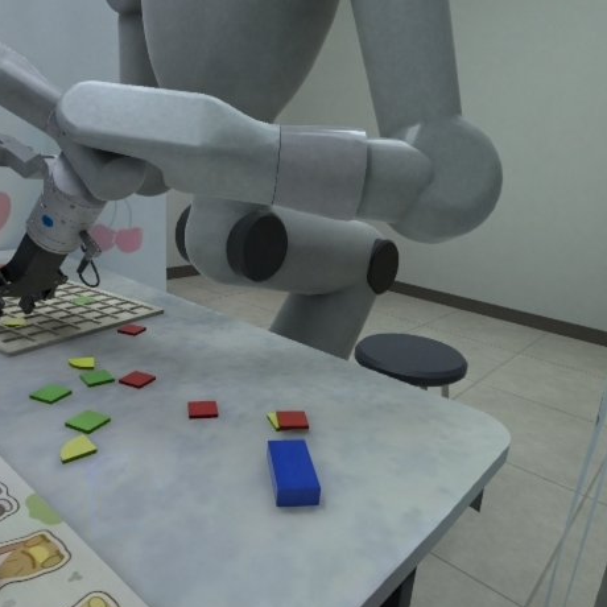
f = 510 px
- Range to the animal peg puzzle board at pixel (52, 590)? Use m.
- It's 0.257 m away.
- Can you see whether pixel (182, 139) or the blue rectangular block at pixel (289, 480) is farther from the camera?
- Pixel (182, 139) is the more distant one.
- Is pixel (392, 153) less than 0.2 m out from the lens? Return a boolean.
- false
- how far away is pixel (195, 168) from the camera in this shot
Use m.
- That's 0.448 m.
